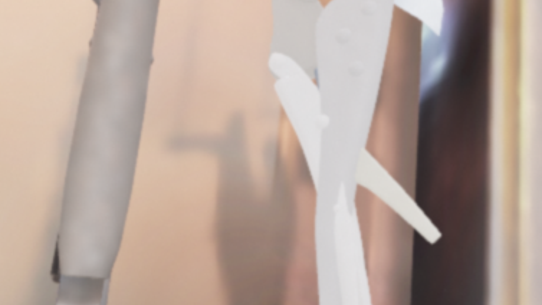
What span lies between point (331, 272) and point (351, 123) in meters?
0.066

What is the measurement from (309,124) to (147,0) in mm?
105

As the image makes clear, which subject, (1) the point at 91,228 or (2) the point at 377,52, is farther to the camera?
(2) the point at 377,52

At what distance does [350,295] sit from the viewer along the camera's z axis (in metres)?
0.221

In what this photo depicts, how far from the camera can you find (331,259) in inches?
9.04

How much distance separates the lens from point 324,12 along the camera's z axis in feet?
0.881

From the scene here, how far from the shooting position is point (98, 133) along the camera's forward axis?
0.488 ft

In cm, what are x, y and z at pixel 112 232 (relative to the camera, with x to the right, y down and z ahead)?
(-3.6, 1.9, 14.0)

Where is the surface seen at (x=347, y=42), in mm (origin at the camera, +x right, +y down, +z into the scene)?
(36, -50, 258)

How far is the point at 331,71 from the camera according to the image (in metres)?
0.257

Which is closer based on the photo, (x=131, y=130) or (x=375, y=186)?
(x=131, y=130)

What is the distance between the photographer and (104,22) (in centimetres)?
16.2

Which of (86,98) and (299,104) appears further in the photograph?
(299,104)

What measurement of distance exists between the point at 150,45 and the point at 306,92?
0.106 m

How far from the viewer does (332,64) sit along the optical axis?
258 mm

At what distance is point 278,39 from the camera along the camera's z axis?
0.277 m

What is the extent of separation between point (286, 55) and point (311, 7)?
0.086 ft
